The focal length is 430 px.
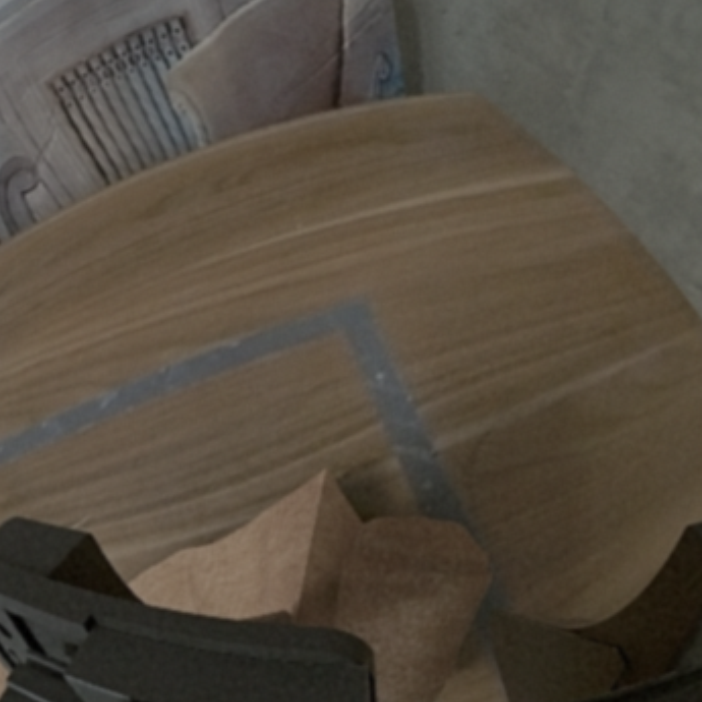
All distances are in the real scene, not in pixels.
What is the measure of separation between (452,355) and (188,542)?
17.0 cm

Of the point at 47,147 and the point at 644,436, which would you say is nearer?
the point at 644,436

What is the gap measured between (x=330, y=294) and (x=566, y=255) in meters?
0.162

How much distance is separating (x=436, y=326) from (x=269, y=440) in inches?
4.37

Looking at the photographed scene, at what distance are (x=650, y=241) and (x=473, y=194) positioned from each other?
0.147 m

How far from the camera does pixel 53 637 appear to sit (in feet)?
0.118

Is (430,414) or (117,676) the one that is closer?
(117,676)

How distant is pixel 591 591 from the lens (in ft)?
0.508

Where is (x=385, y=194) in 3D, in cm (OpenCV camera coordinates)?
(2.4, -11.7, 30.2)

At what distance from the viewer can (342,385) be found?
22.3 centimetres

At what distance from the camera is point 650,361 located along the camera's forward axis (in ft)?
0.703

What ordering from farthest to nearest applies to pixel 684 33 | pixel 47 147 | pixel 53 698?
pixel 47 147
pixel 684 33
pixel 53 698

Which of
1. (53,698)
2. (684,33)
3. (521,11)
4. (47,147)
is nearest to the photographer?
(53,698)

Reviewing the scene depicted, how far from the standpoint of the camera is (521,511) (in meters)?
0.180

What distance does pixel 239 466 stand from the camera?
20.4cm

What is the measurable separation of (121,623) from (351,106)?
44.5cm

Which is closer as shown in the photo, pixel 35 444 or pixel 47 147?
pixel 35 444

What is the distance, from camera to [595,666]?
2.18 inches

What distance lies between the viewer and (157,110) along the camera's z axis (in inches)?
13.74

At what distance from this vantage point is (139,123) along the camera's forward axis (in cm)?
34.9

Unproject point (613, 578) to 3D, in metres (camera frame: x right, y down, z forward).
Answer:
(0.125, 0.109, 0.156)

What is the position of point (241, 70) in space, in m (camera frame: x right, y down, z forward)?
(-0.109, -0.268, 0.338)

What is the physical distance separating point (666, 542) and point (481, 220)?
23.6cm
